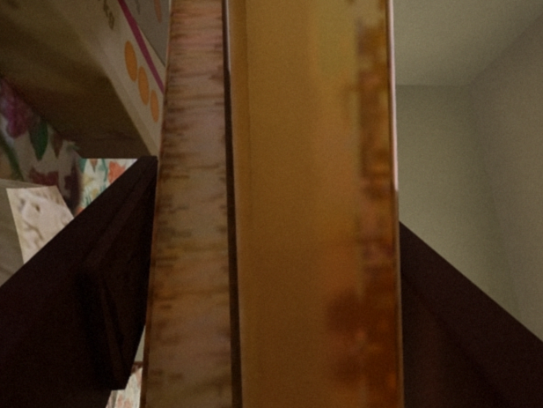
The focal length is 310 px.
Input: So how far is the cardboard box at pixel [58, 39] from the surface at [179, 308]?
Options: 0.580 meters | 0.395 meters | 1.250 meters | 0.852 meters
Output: 0.580 meters
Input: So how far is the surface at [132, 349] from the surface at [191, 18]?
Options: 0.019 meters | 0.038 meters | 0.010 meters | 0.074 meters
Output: 0.074 meters
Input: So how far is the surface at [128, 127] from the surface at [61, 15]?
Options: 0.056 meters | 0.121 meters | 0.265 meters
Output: 0.265 meters
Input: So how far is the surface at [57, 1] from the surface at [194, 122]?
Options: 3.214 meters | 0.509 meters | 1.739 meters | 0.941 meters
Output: 0.509 meters
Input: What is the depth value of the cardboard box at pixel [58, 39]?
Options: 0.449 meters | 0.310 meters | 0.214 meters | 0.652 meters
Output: 0.449 meters
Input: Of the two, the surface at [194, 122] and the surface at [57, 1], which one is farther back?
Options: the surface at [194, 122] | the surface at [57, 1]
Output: the surface at [57, 1]
